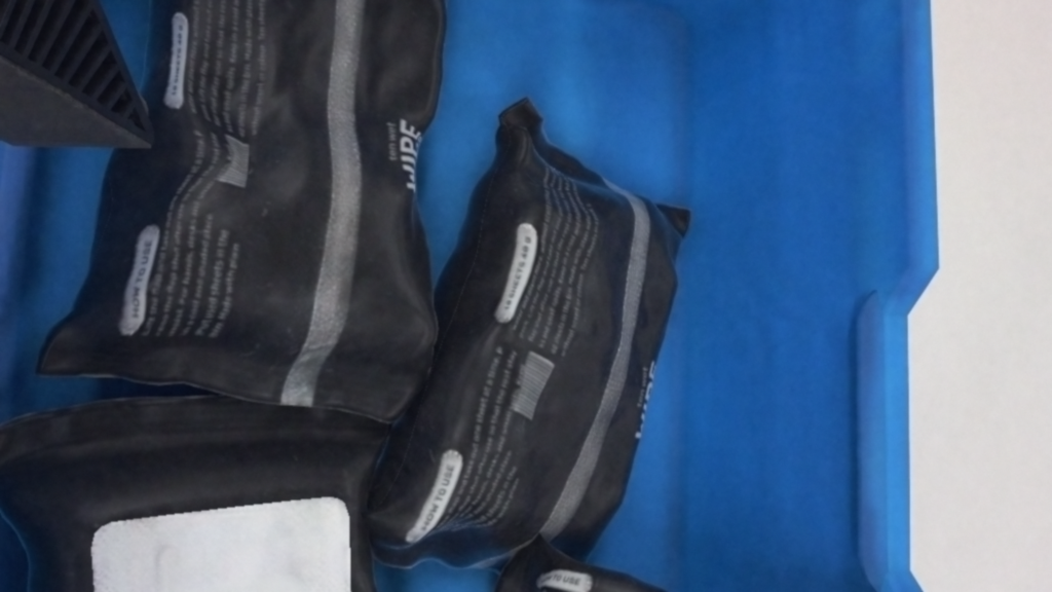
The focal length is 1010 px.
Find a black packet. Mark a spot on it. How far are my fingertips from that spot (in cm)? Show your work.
Where the fingertips would meet: pixel (112, 405), depth ≈ 19.0 cm
Black packet: pixel (581, 290), depth ≈ 25.7 cm
Forward = object depth − fingertip depth = 25.7 − 19.0 = 6.7 cm
Right of the fingertips ≈ 9.2 cm
Down from the fingertips ≈ -2.2 cm
Total distance = √(forward² + right² + down²) = √(6.7² + 9.2² + (-2.2)²) = 11.6 cm
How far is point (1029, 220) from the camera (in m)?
0.409
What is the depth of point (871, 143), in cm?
27.2
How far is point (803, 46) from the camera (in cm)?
29.2
